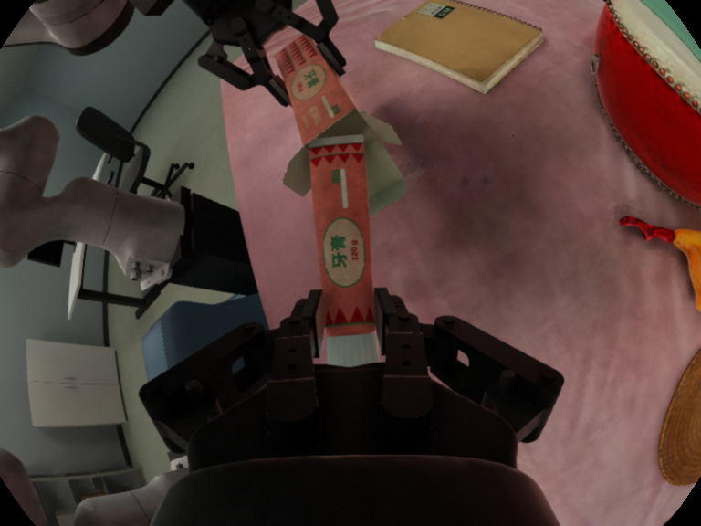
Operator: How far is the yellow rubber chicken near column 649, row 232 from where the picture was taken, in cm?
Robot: 13.9
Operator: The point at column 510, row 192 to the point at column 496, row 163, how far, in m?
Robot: 0.033
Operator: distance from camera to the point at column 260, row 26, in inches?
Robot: 6.9
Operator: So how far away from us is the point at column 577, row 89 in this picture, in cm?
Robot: 19.6
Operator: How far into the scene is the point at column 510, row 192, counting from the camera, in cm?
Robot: 22.4
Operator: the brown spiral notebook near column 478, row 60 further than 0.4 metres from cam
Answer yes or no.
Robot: no
